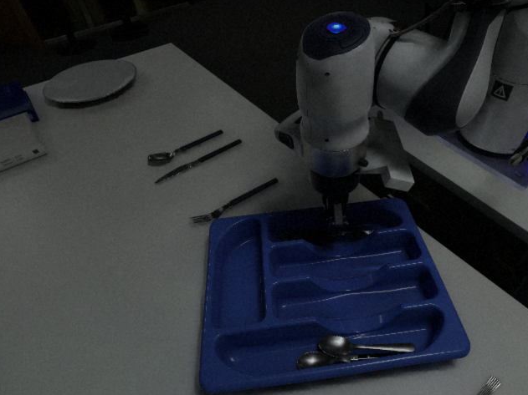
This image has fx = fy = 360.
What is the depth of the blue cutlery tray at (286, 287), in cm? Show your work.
Actual size ≈ 34.6 cm
Edges: (204, 307), (440, 276)
Size in the image = √((440 − 204)² + (307 − 276)²) = 238 px
Distance = focal length × actual size ÷ size in the image = 360 × 34.6 ÷ 238 = 52.3 cm
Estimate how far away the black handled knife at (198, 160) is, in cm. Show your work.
Actual size ≈ 21.3 cm
Edges: (156, 180), (241, 140)
Size in the image = √((241 − 156)² + (180 − 140)²) = 94 px
Distance = focal length × actual size ÷ size in the image = 360 × 21.3 ÷ 94 = 81.6 cm
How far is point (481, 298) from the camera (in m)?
0.56
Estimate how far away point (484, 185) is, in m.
0.70
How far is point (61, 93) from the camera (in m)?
1.07
